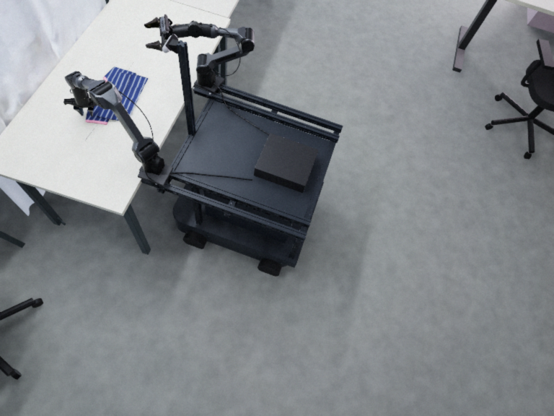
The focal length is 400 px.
(1) Roughly how far is the surface at <233, 193> from the surface at <73, 341> in the actual scene in m?
Solution: My estimate is 1.24 m.
(2) Which is nearest the camera out of the surface at <32, 159> and the surface at <73, 341>?
Solution: Pretty sure it's the surface at <32, 159>.
(3) How far off is the surface at <233, 193> from whoever took this picture in m?
Solution: 1.89 m.
(4) Say which is more distant from the camera: the surface at <133, 13> or the surface at <32, 414>.
Solution: The more distant is the surface at <133, 13>.
(5) I'm wondering how far the surface at <32, 414> is from the surface at <283, 326>. In m, please.
Solution: ~1.35 m
(6) Quick one: depth of the surface at <202, 75> in m?
Solution: About 2.07 m from the camera.
